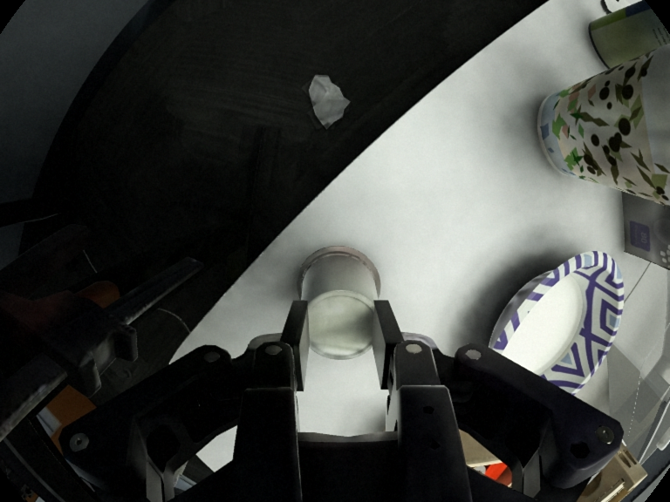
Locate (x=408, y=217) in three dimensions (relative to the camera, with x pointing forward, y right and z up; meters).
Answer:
(0.152, 0.042, 0.019)

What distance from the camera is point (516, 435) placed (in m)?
0.056

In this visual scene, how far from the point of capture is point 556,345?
0.177 m

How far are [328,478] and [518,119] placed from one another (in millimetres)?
197

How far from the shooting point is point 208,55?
0.699 meters

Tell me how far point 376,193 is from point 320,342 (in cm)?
8.3

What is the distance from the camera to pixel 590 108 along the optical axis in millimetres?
81

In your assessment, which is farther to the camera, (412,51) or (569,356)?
(412,51)

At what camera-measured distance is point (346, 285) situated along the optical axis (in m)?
0.119

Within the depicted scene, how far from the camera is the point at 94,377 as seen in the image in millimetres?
81

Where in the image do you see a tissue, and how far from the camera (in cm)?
(321, 96), 72.3 cm

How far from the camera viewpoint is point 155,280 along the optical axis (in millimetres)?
168

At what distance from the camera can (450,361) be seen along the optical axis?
7.8cm

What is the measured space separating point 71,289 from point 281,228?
2.211 ft

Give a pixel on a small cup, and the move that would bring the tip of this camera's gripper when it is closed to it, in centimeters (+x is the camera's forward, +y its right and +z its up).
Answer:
(333, 306), offset (-0.8, -0.3, 0.7)

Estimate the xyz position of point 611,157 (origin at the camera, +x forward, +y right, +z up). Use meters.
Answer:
(0.079, 0.133, 0.045)

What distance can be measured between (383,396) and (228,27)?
1.079 metres

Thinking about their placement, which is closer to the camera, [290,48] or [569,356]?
[569,356]

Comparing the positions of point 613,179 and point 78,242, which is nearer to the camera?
point 613,179
